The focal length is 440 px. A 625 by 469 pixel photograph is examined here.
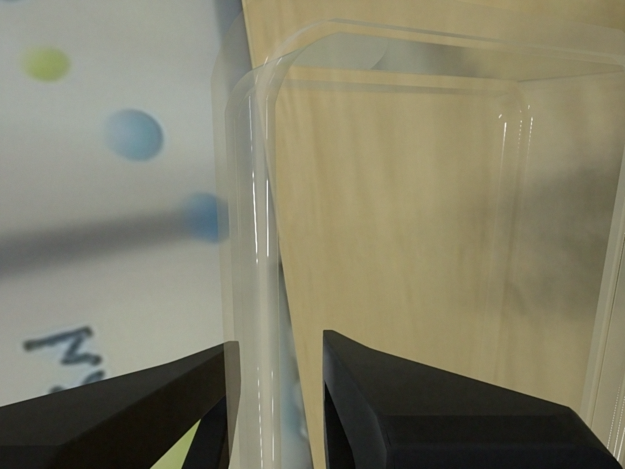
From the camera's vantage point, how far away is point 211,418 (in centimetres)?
9.9

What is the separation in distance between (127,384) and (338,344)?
37 mm

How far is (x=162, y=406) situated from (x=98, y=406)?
0.43 inches

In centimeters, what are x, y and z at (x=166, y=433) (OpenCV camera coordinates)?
(-2.1, 2.8, 6.2)

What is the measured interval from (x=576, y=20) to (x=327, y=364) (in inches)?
7.07

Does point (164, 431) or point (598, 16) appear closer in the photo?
point (164, 431)

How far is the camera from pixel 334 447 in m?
0.090

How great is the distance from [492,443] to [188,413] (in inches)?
2.03

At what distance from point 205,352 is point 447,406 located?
0.062 m

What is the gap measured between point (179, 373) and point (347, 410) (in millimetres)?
28

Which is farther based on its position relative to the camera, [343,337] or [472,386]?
[343,337]

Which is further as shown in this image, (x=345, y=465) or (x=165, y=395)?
(x=345, y=465)

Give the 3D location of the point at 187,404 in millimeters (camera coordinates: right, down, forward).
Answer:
(-20, 27, 71)

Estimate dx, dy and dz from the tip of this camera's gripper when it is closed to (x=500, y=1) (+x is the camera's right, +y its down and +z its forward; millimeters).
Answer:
(93, -138, 85)

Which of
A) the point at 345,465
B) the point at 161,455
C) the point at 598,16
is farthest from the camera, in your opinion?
the point at 598,16

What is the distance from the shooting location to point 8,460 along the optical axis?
0.122 ft

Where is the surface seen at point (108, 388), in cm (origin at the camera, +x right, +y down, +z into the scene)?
(-2.8, 2.1, 6.0)

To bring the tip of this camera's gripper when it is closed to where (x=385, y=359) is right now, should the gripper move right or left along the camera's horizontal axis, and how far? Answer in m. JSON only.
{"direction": "right", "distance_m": 0.019}

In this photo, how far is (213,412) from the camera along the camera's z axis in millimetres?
100

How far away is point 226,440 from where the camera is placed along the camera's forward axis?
9.7cm

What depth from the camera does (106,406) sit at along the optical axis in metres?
0.052

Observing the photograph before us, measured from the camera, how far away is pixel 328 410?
0.097 meters

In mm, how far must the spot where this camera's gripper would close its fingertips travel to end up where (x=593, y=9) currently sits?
181

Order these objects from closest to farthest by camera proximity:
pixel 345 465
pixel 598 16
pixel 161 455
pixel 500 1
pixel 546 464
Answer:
pixel 546 464 < pixel 161 455 < pixel 345 465 < pixel 598 16 < pixel 500 1

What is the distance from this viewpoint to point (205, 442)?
0.094 meters

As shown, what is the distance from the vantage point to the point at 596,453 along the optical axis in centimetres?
3.5

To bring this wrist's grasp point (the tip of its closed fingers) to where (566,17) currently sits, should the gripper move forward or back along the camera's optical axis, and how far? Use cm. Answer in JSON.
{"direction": "forward", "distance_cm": 6.8}
